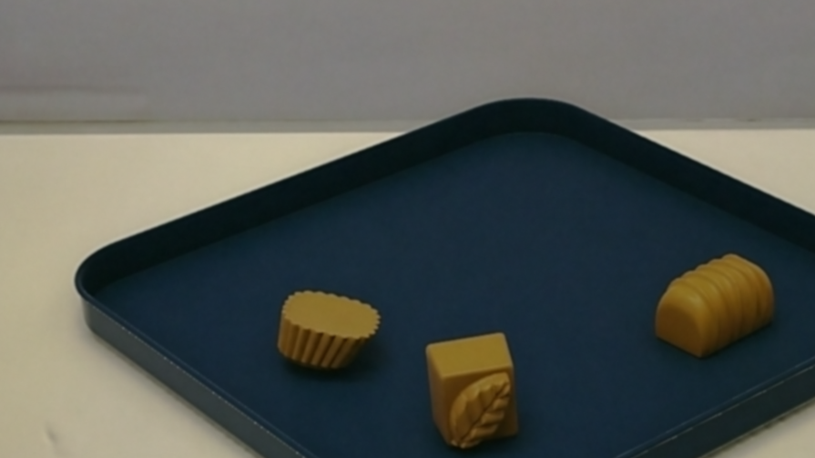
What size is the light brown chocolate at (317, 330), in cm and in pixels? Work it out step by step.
Actual span ≈ 2.4 cm
Opposite edges: (281, 322), (367, 341)
Apparent span = √((367 − 281)² + (341 − 322)²) = 88 px
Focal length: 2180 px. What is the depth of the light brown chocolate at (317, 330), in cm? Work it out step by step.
Distance = focal length × actual span / apparent span = 2180 × 2.4 / 88 = 59.5 cm
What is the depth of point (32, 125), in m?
0.803
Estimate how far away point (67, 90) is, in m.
0.799
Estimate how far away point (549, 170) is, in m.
0.708
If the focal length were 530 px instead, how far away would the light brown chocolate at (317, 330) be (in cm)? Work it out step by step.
Distance = focal length × actual span / apparent span = 530 × 2.4 / 88 = 14.5 cm
